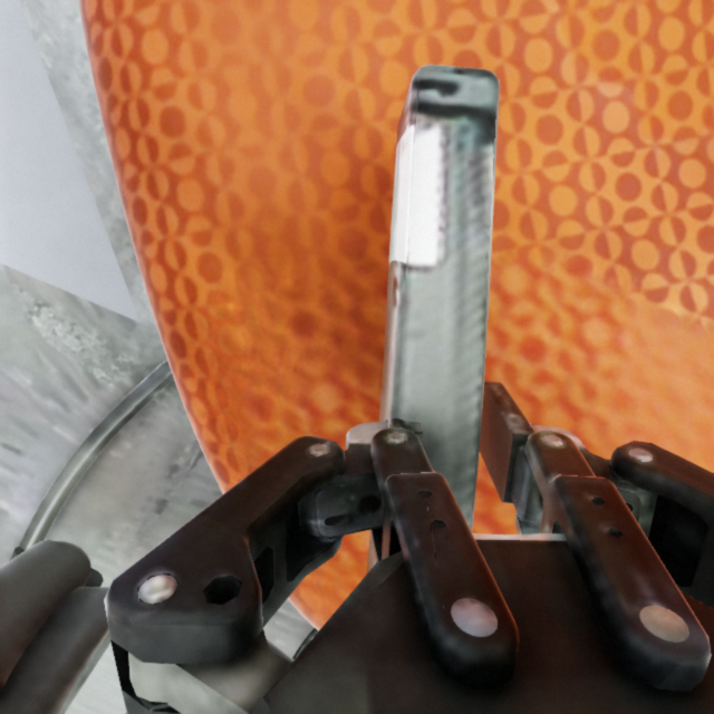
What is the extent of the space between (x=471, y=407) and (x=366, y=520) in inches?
1.59

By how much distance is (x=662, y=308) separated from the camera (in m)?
0.225

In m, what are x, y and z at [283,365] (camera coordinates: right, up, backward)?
(-0.030, -0.003, -0.217)

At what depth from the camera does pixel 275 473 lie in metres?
0.111

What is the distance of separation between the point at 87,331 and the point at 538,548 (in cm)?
69.9

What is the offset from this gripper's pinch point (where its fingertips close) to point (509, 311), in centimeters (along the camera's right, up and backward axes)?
(3.5, 3.5, -4.6)

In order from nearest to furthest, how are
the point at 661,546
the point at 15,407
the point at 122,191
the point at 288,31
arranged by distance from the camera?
the point at 661,546, the point at 288,31, the point at 122,191, the point at 15,407

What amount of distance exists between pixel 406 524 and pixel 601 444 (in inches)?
6.02

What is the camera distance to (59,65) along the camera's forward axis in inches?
25.68

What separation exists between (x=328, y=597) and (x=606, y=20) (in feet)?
0.878

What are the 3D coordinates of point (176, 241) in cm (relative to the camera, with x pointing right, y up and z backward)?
(-7.6, 4.8, -22.3)

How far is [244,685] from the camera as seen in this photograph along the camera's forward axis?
76 millimetres

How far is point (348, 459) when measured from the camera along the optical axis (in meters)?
0.127

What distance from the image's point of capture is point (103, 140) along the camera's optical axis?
663 mm

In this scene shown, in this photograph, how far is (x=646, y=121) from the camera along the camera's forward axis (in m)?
0.229

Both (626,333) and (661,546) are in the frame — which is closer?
(661,546)

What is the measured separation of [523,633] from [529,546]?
0.021 m

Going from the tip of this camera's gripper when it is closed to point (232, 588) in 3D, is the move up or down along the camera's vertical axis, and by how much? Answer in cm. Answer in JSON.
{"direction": "down", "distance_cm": 2.0}

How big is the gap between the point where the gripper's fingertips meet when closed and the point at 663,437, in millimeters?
107

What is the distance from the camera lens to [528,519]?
0.130 m

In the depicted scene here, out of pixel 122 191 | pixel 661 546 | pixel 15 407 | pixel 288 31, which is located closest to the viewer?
pixel 661 546

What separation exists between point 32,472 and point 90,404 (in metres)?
0.117

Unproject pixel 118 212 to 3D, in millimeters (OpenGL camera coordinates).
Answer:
(-300, 182, -671)

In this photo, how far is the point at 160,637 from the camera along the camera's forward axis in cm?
7.6

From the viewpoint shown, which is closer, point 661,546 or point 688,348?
point 661,546

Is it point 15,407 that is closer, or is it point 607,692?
point 607,692

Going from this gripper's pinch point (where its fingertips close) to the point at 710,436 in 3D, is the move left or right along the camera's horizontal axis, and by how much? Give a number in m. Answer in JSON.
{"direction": "right", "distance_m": 0.116}
